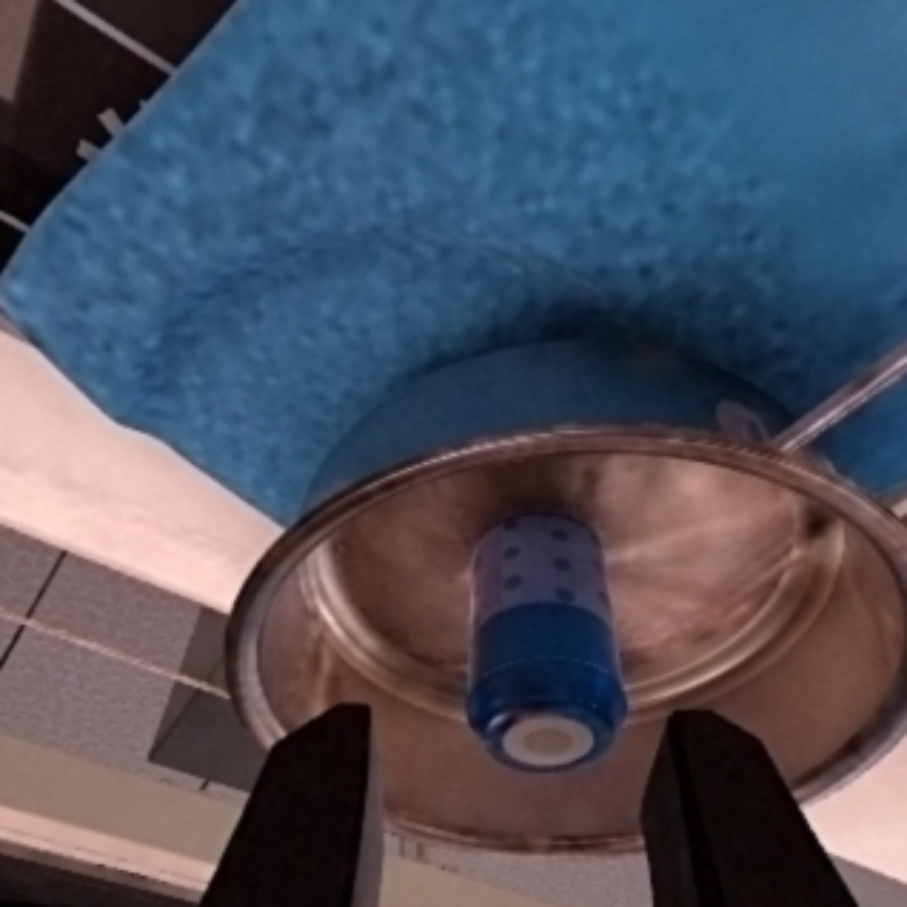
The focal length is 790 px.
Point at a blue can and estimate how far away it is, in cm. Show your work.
Pixel: (554, 597)
Edge pixels: (546, 511), (546, 772)
Span in pixels = 772 - 511 = 261 px
Physical span ≈ 3.8 cm
Depth = focal length · physical span / span in pixels = 790 · 3.8 / 261 = 11.5 cm
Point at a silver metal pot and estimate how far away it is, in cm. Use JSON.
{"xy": [671, 494], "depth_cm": 12.2}
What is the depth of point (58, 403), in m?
0.13
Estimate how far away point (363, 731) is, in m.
0.10
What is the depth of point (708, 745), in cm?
9.5
